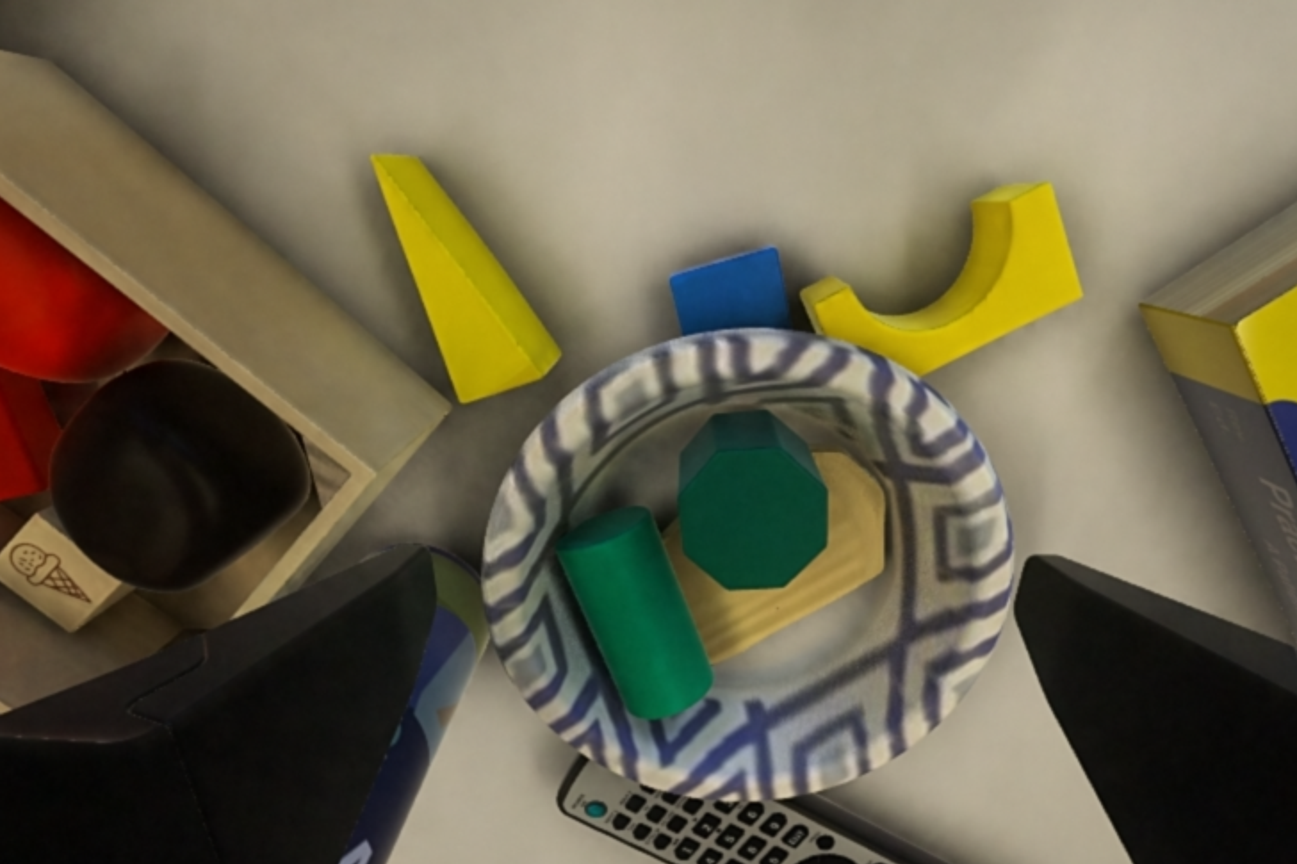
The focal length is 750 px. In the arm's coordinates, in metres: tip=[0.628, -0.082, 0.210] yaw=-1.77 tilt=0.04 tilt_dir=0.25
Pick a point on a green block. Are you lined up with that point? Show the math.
Green block: pixel (617, 574)
Where the gripper would land: (708, 400)
Offset right in the picture ~ -0.025 m
Offset up in the picture ~ -0.045 m
Picture right, in the arm's axes = (cos(yaw), sin(yaw)) = (cos(-1.77), sin(-1.77)) = (-0.198, -0.980)
Picture up, in the arm's axes = (-sin(yaw), cos(yaw)) = (0.980, -0.198)
Move = offset right * picture right + offset up * picture up = -0.025 * (-0.198, -0.980) + (-0.045) * (0.980, -0.198) = (-0.039, 0.033) m
New position = tip + move = (0.628, -0.082) + (-0.039, 0.033) = (0.589, -0.049) m
Distance to move = sqrt((-0.039)**2 + 0.033**2) = 0.051 m
Lined up (within 0.02 m)? 0.051 >= 0.02, so no
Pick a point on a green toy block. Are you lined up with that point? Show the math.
Green toy block: pixel (742, 519)
Where the gripper would land: (708, 400)
Offset right in the picture ~ 0.008 m
Offset up in the picture ~ -0.021 m
Picture right, in the arm's axes = (cos(yaw), sin(yaw)) = (cos(-1.77), sin(-1.77)) = (-0.198, -0.980)
Picture up, in the arm's axes = (-sin(yaw), cos(yaw)) = (0.980, -0.198)
Move = offset right * picture right + offset up * picture up = 0.008 * (-0.198, -0.980) + (-0.021) * (0.980, -0.198) = (-0.022, -0.004) m
New position = tip + move = (0.628, -0.082) + (-0.022, -0.004) = (0.606, -0.086) m
Distance to move = sqrt((-0.022)**2 + (-0.004)**2) = 0.022 m
Lined up (within 0.02 m)? 0.022 >= 0.02, so no
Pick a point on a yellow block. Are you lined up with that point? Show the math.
Yellow block: pixel (464, 289)
Where the gripper would land: (708, 400)
Offset right in the picture ~ -0.062 m
Offset up in the picture ~ 0.030 m
Picture right, in the arm's axes = (cos(yaw), sin(yaw)) = (cos(-1.77), sin(-1.77)) = (-0.198, -0.980)
Picture up, in the arm's axes = (-sin(yaw), cos(yaw)) = (0.980, -0.198)
Move = offset right * picture right + offset up * picture up = -0.062 * (-0.198, -0.980) + 0.030 * (0.980, -0.198) = (0.042, 0.055) m
New position = tip + move = (0.628, -0.082) + (0.042, 0.055) = (0.670, -0.027) m
Distance to move = sqrt(0.042**2 + 0.055**2) = 0.069 m
Lined up (within 0.02 m)? 0.069 >= 0.02, so no
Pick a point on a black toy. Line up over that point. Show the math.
Black toy: pixel (232, 467)
Where the gripper would land: (708, 400)
Offset right in the picture ~ -0.122 m
Offset up in the picture ~ -0.012 m
Picture right, in the arm's axes = (cos(yaw), sin(yaw)) = (cos(-1.77), sin(-1.77)) = (-0.198, -0.980)
Picture up, in the arm's axes = (-sin(yaw), cos(yaw)) = (0.980, -0.198)
Move = offset right * picture right + offset up * picture up = -0.122 * (-0.198, -0.980) + (-0.012) * (0.980, -0.198) = (0.012, 0.122) m
New position = tip + move = (0.628, -0.082) + (0.012, 0.122) = (0.640, 0.040) m
Distance to move = sqrt(0.012**2 + 0.122**2) = 0.123 m
Lined up before the move (within 0.02 m)? 0.123 >= 0.02, so no
